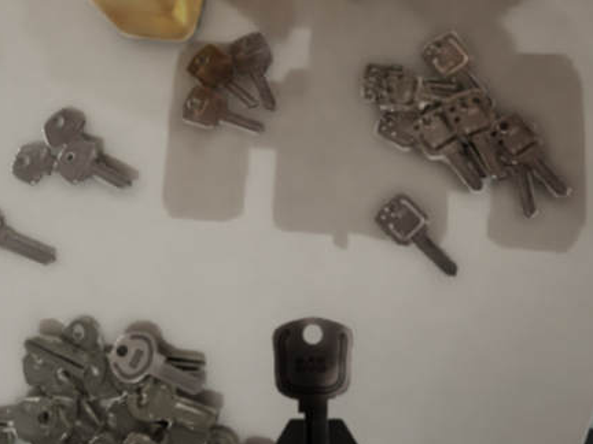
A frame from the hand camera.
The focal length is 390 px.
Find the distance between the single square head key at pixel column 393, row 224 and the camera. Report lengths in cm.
about 18.4 cm
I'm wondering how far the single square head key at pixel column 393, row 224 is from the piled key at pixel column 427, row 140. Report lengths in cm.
about 4.4 cm
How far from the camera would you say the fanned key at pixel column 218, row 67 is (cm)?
about 21.2 cm
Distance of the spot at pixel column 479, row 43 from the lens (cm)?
about 19.4 cm
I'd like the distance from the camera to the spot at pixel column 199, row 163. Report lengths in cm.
about 20.7 cm
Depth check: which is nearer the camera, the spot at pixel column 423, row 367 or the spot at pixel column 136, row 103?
the spot at pixel column 423, row 367
